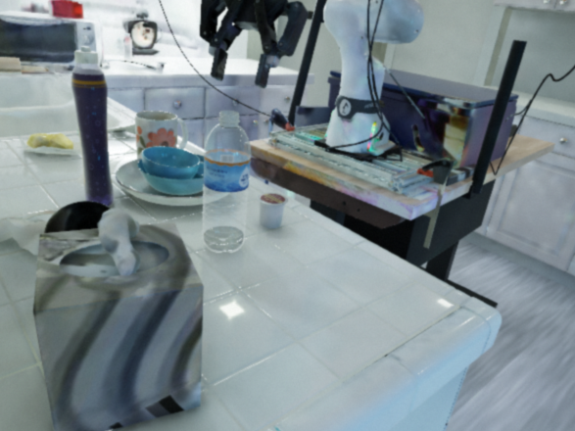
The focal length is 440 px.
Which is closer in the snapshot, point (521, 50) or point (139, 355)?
point (139, 355)

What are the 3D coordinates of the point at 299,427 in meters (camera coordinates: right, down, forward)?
(0.010, 0.182, 0.379)

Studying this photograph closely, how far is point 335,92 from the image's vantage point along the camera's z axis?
60.02 inches

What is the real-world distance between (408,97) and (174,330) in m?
1.10

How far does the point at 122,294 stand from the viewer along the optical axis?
0.32 metres

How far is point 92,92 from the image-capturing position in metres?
0.65

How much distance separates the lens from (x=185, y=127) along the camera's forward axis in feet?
3.19

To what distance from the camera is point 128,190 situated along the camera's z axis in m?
0.73

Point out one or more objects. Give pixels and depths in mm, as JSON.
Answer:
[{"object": "clear water bottle", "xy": [221, 162], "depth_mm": 569}, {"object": "striped tissue box", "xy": [140, 355], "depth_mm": 339}, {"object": "purple dish soap bottle", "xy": [90, 92], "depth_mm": 646}]

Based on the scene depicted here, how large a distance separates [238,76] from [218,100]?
152 millimetres

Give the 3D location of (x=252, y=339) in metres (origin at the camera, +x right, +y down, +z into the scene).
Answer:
(-0.038, 0.133, 0.477)

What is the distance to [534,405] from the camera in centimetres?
165.1

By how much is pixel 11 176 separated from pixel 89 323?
0.62 m

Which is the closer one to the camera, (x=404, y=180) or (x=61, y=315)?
(x=61, y=315)

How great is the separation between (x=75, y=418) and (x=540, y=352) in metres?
2.09

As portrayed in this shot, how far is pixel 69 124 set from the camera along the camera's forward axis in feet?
4.60

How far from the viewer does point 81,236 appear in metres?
0.38

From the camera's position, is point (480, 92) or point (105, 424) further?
point (480, 92)
